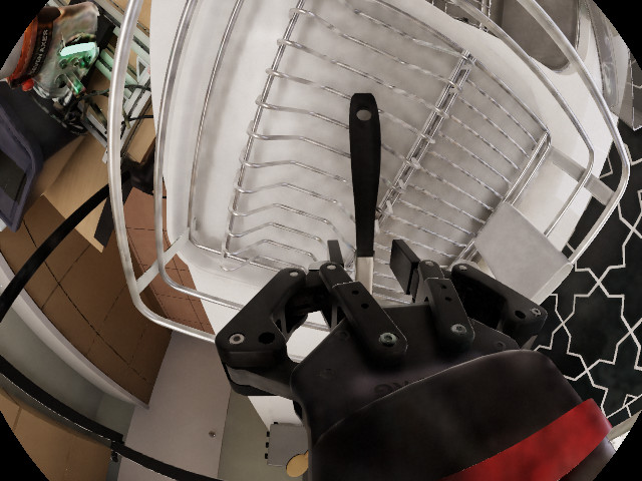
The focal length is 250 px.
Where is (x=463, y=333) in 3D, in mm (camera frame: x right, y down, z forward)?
(46, 30, 68)

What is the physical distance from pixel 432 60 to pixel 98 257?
177.1 cm

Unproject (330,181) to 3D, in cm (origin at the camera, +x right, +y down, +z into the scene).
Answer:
(1.0, -5.9, 24.7)

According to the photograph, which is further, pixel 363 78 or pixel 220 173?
pixel 220 173

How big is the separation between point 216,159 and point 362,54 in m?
0.172

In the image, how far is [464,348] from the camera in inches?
2.58

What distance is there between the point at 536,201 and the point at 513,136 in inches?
4.74

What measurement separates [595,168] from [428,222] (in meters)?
0.332

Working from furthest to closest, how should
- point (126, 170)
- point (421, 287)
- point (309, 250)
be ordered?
1. point (126, 170)
2. point (309, 250)
3. point (421, 287)

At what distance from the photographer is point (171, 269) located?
160.9cm

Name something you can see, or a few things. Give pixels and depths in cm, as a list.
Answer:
- black-handled utensil [369, 166]: 17.7 cm
- metal dish rack [118, 71]: 7.4 cm
- utensil holder [546, 268]: 15.3 cm

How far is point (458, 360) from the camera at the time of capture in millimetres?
65

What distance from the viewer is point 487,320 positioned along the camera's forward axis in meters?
0.104

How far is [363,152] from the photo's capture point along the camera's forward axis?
0.575 ft

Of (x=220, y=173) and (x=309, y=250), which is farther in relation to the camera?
(x=309, y=250)

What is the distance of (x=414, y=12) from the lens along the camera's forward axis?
14.3 cm

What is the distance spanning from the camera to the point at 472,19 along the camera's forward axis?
0.915ft

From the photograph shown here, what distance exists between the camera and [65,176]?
41.1cm
